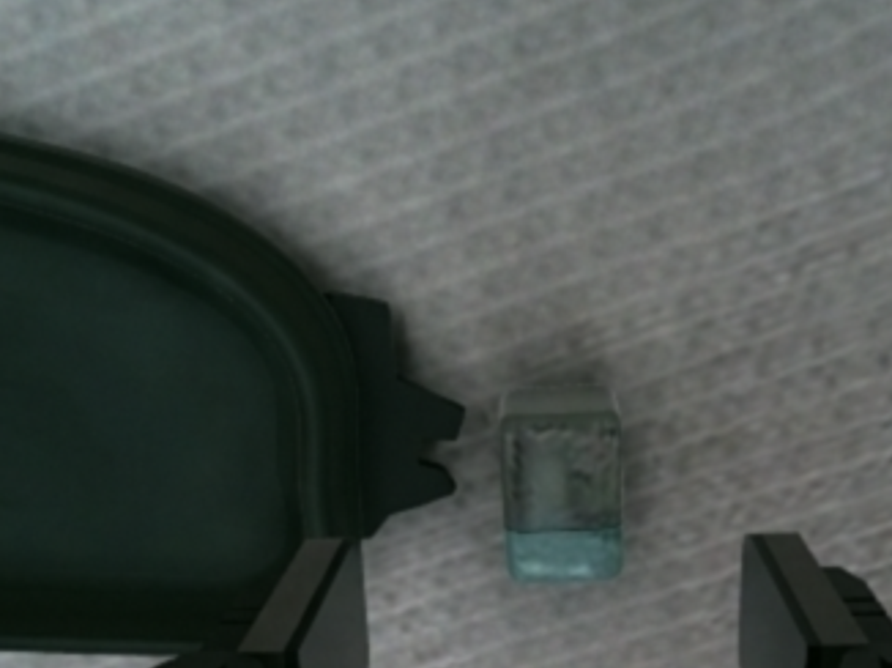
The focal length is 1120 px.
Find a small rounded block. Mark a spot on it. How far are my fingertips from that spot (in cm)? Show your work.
Where the fingertips would meet: at (551, 611), depth ≈ 15.2 cm
Small rounded block: at (534, 562), depth ≈ 21.9 cm
Forward = object depth − fingertip depth = 21.9 − 15.2 = 6.7 cm
Right of the fingertips ≈ -0.2 cm
Down from the fingertips ≈ -0.3 cm
Total distance = √(forward² + right² + down²) = √(6.7² + (-0.2)² + (-0.3)²) = 6.7 cm
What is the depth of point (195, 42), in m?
0.207
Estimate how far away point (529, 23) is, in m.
0.205
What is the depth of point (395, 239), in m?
0.220
